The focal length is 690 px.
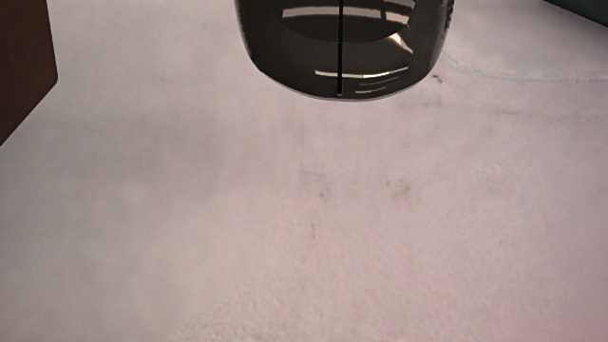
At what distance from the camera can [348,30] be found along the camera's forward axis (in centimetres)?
10.6

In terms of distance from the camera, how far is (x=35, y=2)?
0.086 meters

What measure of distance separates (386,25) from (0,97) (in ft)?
0.186

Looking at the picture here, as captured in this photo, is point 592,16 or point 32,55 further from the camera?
point 592,16

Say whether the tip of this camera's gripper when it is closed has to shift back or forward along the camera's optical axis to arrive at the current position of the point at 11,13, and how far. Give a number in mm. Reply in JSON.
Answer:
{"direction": "back", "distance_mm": 19}

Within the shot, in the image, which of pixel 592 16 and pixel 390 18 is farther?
pixel 592 16

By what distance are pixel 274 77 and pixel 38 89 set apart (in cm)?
3.6

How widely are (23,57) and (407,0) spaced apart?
5.8cm

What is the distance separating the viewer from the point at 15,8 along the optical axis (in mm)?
81

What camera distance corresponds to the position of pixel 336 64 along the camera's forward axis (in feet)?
0.345

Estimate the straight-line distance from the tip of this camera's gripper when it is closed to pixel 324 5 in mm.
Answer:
9

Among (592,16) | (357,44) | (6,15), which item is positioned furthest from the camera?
(592,16)

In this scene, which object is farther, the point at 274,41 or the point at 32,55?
the point at 274,41

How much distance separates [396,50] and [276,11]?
20 millimetres

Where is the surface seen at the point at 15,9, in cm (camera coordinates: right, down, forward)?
(-3.4, -1.9, 8.1)

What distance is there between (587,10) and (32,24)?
11.25 inches

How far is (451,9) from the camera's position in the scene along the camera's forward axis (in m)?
0.119

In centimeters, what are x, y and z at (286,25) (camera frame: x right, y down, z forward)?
(-0.3, -2.2, 10.7)

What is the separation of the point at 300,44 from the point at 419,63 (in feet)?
0.062

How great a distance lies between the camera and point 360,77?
0.105 meters

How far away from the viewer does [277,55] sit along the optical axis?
10.7 centimetres

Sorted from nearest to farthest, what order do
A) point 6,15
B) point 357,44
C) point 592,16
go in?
point 6,15 < point 357,44 < point 592,16

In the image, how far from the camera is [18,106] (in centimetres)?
8.3

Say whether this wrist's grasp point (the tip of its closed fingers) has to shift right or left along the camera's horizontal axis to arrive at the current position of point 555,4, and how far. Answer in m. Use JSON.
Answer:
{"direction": "right", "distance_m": 0.111}

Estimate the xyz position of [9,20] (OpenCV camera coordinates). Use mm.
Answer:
(-34, -17, 79)

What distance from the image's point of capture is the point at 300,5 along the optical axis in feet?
0.356

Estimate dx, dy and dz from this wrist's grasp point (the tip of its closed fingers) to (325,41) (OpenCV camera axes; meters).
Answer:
(-0.001, 0.005, 0.006)
